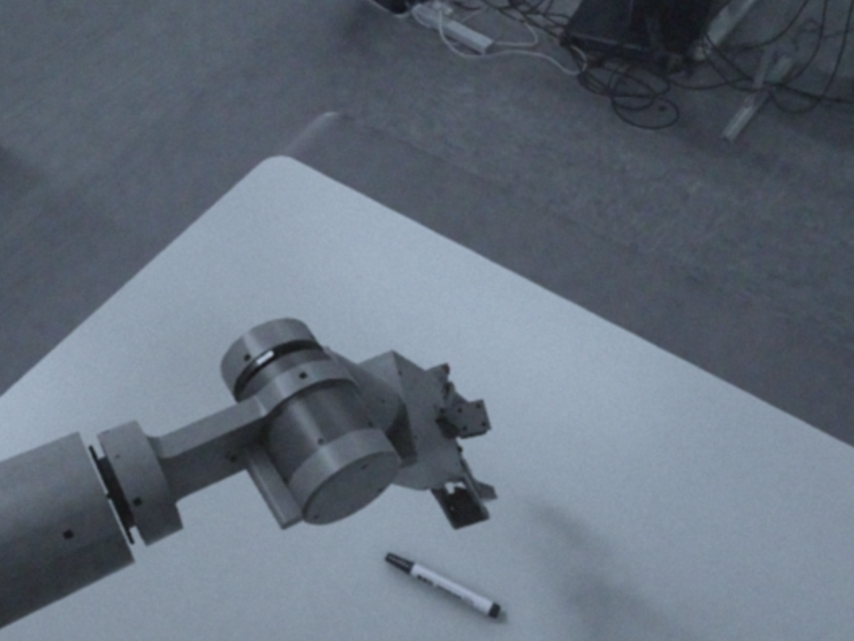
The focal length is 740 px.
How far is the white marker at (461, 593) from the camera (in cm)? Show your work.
True span ≈ 12.0 cm
Endpoints: (396, 561), (498, 612)
Span in pixels = √((498 − 396)² + (612 − 561)²) = 114 px
Depth = focal length × true span ÷ span in pixels = 740 × 12.0 ÷ 114 = 77.9 cm
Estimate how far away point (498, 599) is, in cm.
78.8
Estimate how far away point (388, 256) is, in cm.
104.6
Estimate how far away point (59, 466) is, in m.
0.335
